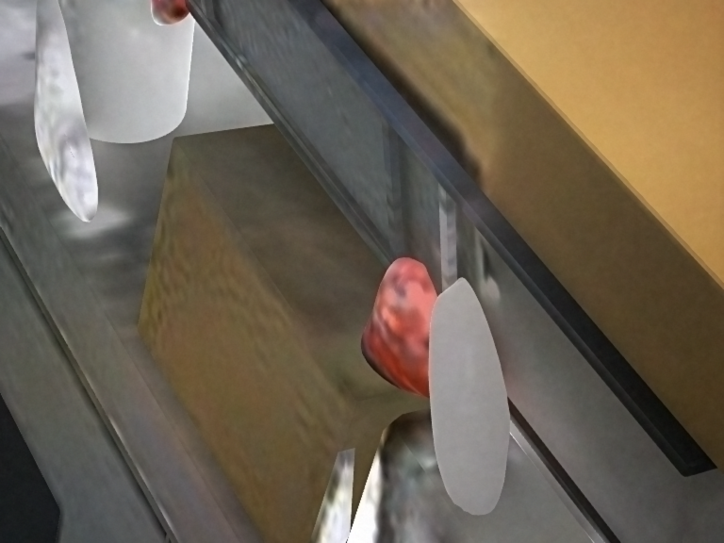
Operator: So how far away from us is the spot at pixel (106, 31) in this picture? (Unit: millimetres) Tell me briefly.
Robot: Estimated at 944 mm.
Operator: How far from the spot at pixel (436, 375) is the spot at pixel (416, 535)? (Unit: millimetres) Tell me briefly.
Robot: approx 73 mm
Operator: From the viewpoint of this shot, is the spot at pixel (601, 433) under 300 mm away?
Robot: no
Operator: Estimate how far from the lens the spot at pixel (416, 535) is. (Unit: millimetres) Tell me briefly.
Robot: Somewhere near 679 mm.
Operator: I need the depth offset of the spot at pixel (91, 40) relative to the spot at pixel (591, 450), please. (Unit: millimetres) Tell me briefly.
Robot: The spot at pixel (91, 40) is 338 mm farther back.
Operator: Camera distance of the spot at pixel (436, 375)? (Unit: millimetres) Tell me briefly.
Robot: Depth: 645 mm.
